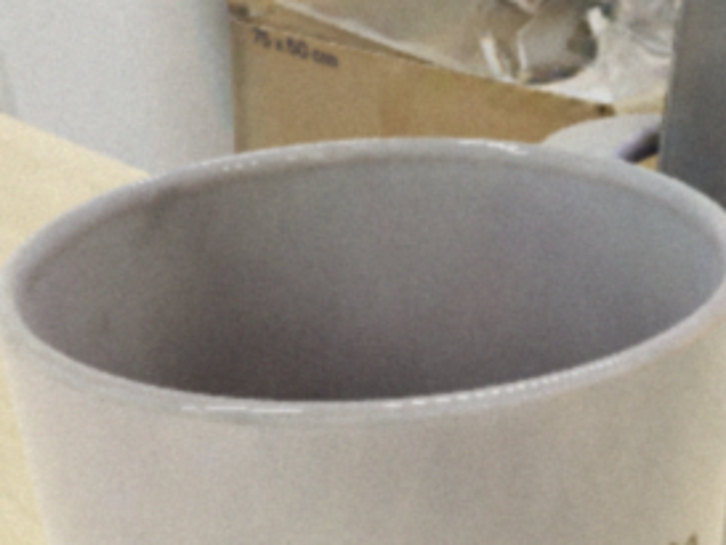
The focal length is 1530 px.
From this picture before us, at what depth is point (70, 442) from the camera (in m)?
0.152

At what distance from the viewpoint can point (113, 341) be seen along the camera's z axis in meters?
0.195

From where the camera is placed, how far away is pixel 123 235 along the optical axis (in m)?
0.197

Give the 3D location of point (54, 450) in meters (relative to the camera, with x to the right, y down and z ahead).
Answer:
(-0.031, 0.018, 0.155)

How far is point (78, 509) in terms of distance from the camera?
6.14 inches

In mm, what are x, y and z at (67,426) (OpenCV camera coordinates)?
(-29, 15, 151)

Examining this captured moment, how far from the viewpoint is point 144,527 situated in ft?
0.488

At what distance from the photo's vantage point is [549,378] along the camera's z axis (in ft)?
0.456

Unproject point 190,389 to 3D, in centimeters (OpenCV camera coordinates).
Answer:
(-2.3, 1.6, 20.8)

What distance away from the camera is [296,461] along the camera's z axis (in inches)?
5.44

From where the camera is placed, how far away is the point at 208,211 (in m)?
0.206

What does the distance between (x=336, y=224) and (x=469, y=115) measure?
1218mm

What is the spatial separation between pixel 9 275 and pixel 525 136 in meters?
1.219

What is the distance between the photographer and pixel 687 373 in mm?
148
